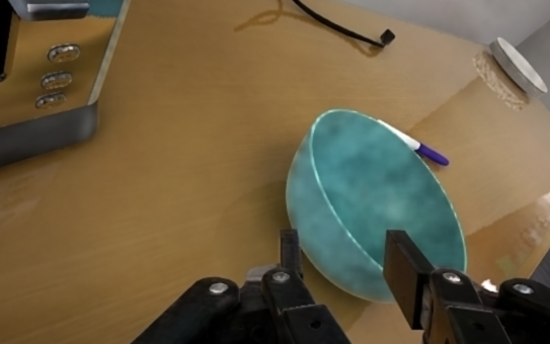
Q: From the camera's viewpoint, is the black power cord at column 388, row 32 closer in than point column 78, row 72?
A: No.
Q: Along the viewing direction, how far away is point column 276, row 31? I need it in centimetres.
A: Roughly 52.7 cm.
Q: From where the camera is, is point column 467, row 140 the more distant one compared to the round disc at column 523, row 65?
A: No.
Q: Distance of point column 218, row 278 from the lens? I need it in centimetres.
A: Roughly 12.2 cm.
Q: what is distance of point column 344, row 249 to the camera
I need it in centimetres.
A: Roughly 27.0 cm.
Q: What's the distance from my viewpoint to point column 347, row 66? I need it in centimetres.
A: Roughly 60.0 cm.
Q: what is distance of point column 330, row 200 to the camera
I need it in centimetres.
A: Roughly 38.9 cm.
